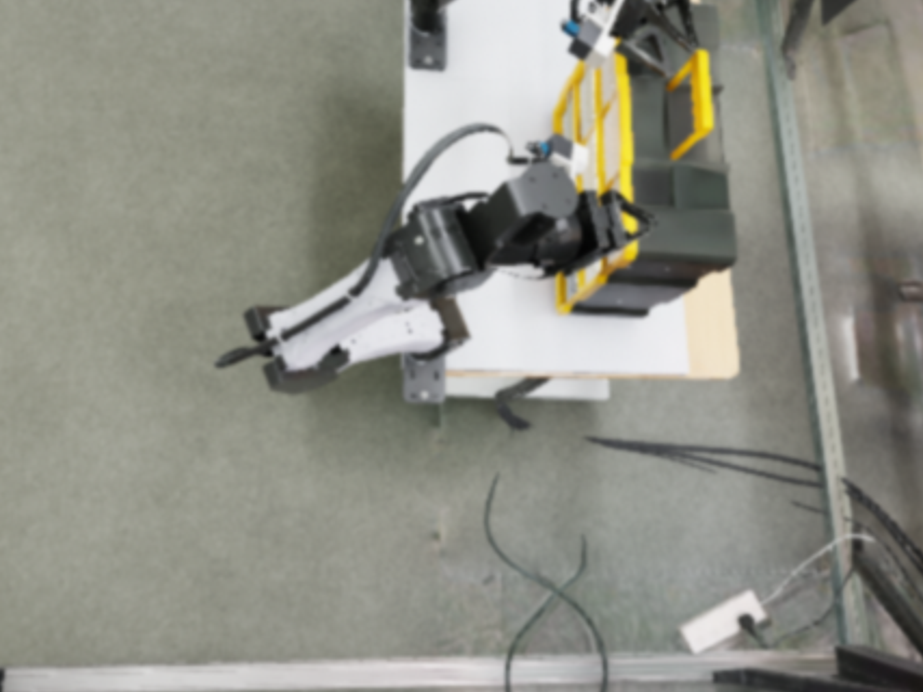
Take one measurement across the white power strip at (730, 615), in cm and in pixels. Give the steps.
True size ≈ 22.4 cm
Endpoints: (683, 640), (758, 602)
Size in the image = √((758 − 683)² + (640 − 602)²) = 84 px
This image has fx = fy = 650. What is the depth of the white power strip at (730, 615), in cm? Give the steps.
Distance from the camera = focal length × true size / size in the image = 650 × 22.4 / 84 = 173.3 cm
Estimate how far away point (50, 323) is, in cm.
165.7
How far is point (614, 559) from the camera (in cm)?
167.5
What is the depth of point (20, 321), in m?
1.651
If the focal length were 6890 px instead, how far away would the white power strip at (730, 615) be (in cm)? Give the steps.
Distance from the camera = focal length × true size / size in the image = 6890 × 22.4 / 84 = 1837.3 cm
